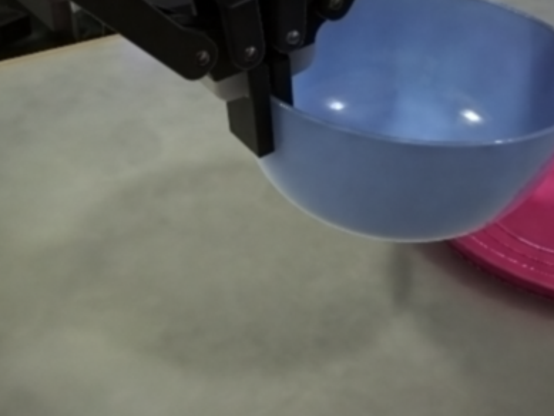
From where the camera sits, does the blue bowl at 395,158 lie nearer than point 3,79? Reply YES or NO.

YES

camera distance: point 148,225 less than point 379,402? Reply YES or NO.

NO

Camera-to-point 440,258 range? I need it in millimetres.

Roughly 368 millimetres

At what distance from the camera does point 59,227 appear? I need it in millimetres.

Roughly 367 millimetres

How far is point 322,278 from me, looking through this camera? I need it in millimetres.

Roughly 351 millimetres

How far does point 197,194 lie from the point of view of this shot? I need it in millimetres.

Roughly 397 millimetres

